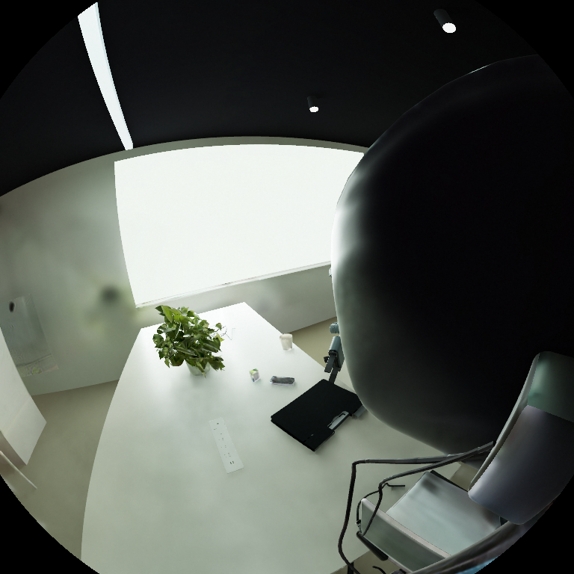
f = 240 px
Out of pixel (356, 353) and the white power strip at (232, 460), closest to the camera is pixel (356, 353).
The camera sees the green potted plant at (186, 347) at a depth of 107.5cm.
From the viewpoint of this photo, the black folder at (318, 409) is 85.1cm away.
